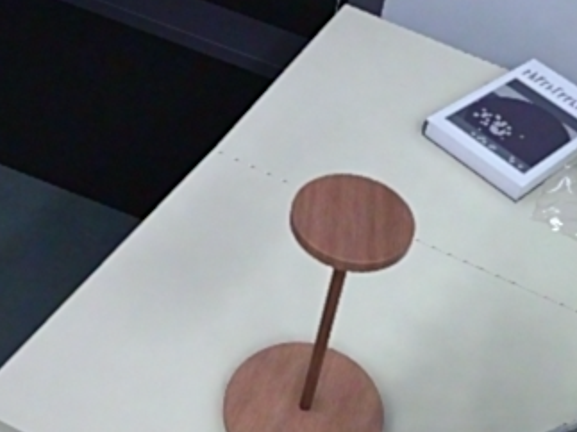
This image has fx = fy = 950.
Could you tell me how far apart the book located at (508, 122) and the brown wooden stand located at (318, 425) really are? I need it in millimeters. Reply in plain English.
Close to 515 millimetres.

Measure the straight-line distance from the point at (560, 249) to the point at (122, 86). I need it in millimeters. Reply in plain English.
Approximately 1065 millimetres.

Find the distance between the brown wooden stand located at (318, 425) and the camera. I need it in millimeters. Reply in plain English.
About 854 millimetres from the camera.

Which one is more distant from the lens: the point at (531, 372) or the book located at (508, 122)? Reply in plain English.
I'd go with the book located at (508, 122).

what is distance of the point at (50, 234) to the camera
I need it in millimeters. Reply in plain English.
I'd estimate 2043 millimetres.

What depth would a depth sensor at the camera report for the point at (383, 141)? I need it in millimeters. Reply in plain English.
Around 1166 millimetres.

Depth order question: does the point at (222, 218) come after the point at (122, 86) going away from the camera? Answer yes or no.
No.

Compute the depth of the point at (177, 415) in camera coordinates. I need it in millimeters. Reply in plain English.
I'd estimate 860 millimetres.

